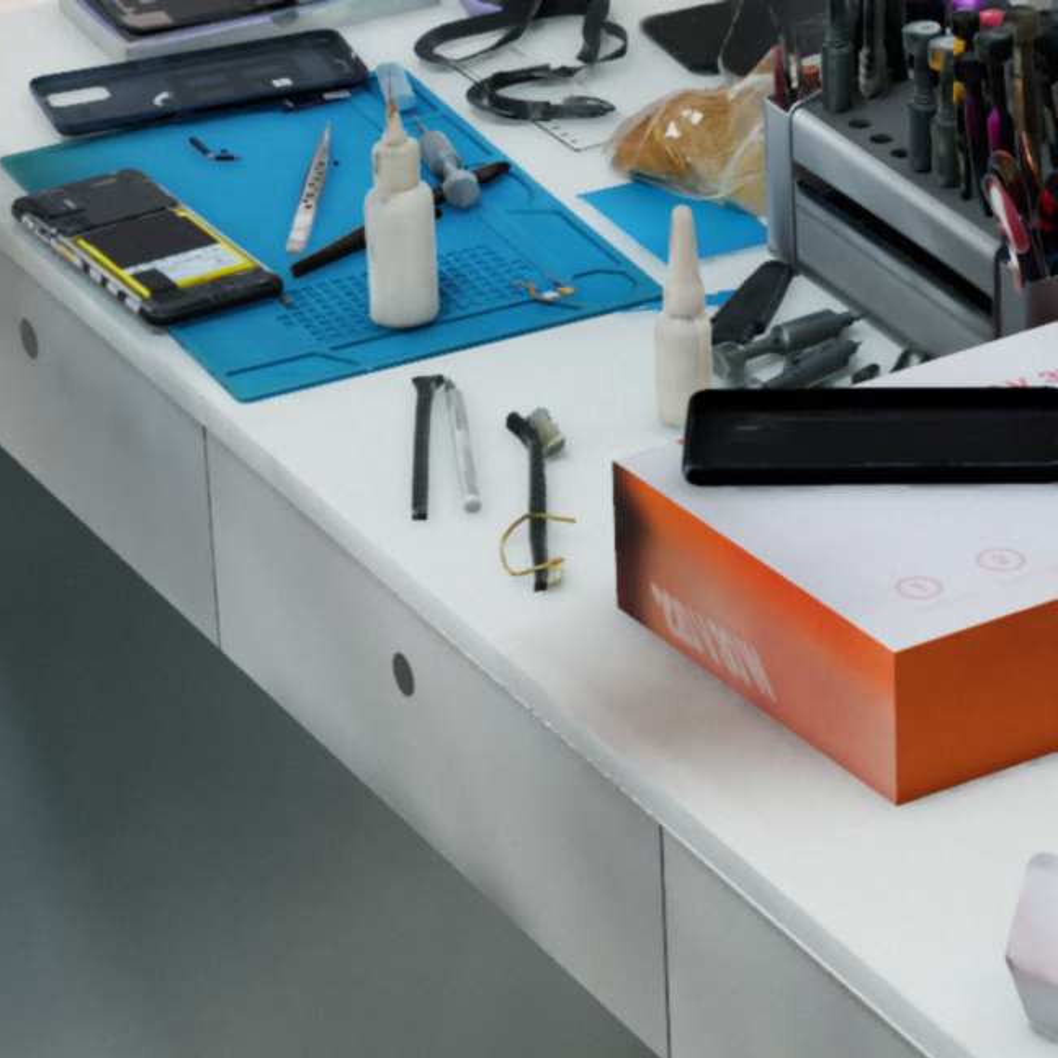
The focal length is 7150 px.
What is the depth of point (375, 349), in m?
3.425
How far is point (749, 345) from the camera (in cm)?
336.9
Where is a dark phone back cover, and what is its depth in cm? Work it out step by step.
Position in the image: (126, 87)
Endpoints: (41, 108), (356, 55)
Apparent size = sqrt((356 - 41)^2 + (108 - 55)^2) = 319 px
Physical size: about 16.8 cm
Distance = focal length * physical size / apparent size = 7150 * 16.8 / 319 = 376.6 cm
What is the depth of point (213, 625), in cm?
347.0
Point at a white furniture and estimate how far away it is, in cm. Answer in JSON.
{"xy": [479, 789], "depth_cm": 321.8}
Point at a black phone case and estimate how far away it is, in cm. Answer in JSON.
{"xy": [1001, 440], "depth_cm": 312.9}
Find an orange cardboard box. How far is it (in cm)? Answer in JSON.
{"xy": [929, 702], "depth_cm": 298.9}
